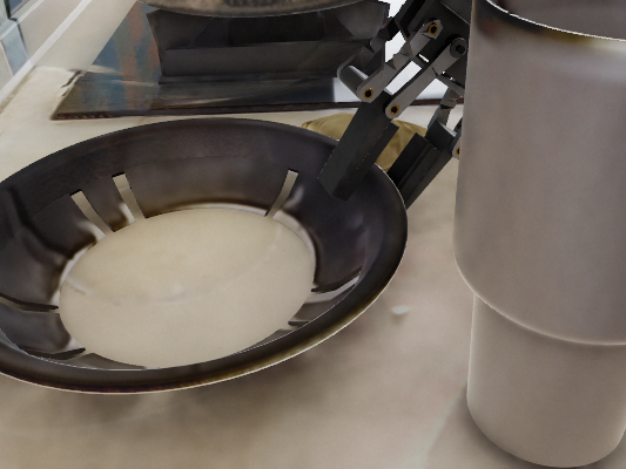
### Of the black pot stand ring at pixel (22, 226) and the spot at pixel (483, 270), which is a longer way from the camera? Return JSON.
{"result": "black pot stand ring at pixel (22, 226)"}

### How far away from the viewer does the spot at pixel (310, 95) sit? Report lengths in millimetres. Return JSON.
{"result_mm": 610}

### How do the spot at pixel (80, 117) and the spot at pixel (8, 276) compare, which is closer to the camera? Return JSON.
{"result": "spot at pixel (8, 276)"}

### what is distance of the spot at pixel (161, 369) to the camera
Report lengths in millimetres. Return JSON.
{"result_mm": 290}

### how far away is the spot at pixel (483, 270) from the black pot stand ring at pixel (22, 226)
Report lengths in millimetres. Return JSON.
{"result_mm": 301}

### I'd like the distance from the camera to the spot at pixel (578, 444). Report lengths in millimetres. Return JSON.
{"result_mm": 278}

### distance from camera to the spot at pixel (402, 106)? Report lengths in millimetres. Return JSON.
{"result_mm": 373}

